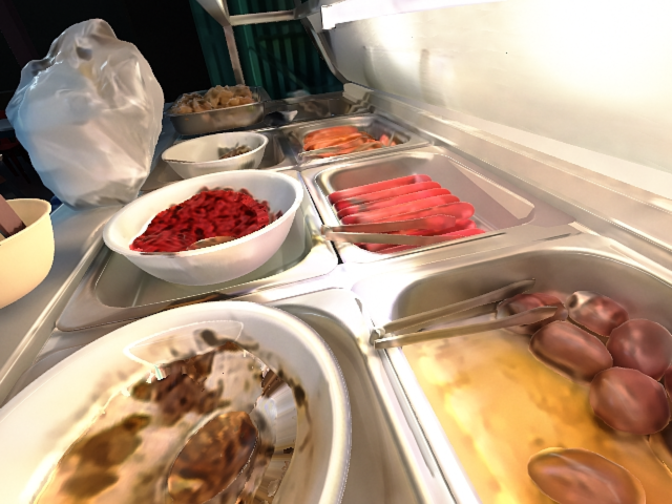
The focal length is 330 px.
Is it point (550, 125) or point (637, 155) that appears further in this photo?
point (550, 125)

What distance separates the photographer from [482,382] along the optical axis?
278 millimetres

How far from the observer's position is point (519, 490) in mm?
214

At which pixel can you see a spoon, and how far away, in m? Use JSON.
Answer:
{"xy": [196, 475], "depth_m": 0.224}

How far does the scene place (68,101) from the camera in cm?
41.9

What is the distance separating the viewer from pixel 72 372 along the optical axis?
9.59 inches

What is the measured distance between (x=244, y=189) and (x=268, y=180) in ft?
0.162

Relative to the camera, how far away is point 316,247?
0.360 metres

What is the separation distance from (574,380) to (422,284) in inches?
5.62

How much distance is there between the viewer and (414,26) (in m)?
0.463

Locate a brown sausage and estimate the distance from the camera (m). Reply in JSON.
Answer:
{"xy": [575, 344], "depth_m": 0.274}

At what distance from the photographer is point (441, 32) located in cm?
40.5

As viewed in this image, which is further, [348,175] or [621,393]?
[348,175]

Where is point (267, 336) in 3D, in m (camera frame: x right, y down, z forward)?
(-0.057, 0.070, 0.273)

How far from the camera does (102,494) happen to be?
20.9cm

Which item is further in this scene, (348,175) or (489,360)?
(348,175)

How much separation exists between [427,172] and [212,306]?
0.470 m

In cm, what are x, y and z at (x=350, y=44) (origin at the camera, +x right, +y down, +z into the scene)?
(3.4, -49.8, 79.8)

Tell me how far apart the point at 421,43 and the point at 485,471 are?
0.506m
